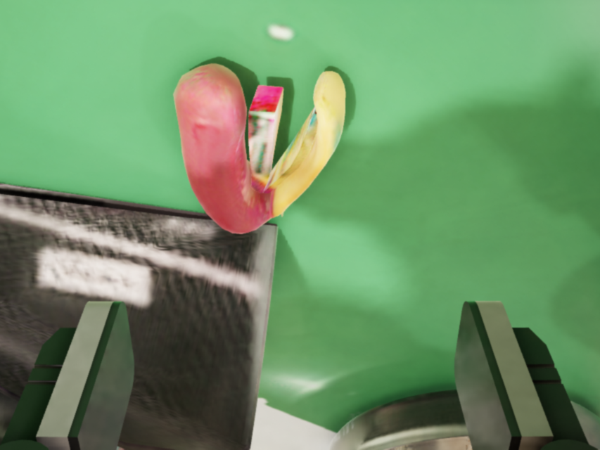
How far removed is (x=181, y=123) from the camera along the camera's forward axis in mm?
214

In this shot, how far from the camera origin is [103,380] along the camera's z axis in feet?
0.445

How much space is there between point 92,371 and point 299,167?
0.366 feet

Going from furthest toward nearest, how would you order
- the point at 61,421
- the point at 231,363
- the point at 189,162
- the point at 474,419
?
the point at 231,363, the point at 189,162, the point at 474,419, the point at 61,421

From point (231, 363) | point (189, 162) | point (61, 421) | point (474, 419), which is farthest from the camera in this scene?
point (231, 363)

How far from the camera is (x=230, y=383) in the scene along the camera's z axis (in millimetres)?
241

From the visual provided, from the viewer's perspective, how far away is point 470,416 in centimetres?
14.8

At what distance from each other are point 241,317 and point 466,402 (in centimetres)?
11.5

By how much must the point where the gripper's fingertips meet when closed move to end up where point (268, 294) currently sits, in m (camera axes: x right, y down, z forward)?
(-0.010, 0.001, 0.103)

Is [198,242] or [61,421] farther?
[198,242]

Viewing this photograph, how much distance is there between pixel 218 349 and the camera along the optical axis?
9.68 inches

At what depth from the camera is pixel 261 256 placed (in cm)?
26.8

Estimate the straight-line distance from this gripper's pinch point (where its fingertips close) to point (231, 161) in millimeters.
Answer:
76

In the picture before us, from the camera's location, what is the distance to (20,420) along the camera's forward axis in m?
0.128

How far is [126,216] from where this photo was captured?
10.32 inches

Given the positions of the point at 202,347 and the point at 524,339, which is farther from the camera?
the point at 202,347

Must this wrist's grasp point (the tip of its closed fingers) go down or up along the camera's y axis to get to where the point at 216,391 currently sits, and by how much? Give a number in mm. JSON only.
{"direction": "down", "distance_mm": 30}

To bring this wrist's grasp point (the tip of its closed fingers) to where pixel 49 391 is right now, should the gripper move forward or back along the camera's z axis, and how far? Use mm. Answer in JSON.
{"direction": "back", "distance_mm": 24}

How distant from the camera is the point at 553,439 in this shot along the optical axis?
0.412ft

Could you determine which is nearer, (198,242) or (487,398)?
(487,398)

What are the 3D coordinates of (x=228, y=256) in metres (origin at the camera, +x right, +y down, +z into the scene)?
(-0.025, 0.011, 0.265)

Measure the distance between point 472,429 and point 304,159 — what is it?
4.07 inches

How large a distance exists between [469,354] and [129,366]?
6.9 centimetres

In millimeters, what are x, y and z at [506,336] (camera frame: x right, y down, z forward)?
(38, 20, 141)

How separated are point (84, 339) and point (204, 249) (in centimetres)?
12.5

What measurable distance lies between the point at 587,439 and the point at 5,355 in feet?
0.947

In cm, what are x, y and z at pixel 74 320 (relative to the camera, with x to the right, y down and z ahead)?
(-7.0, 3.0, 23.9)
